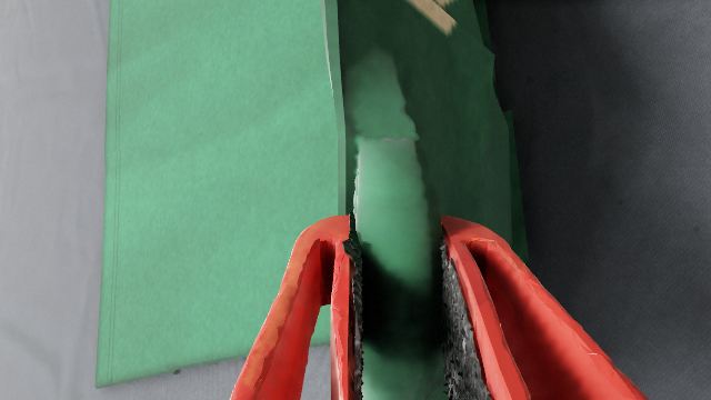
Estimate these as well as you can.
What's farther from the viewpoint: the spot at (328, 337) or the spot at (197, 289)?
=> the spot at (197, 289)
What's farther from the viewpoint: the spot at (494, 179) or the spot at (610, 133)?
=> the spot at (610, 133)
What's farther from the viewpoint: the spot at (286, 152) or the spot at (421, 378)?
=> the spot at (286, 152)
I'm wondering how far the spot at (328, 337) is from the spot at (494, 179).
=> 124 mm
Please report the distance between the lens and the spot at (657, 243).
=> 215 mm
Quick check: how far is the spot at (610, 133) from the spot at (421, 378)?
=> 170 mm
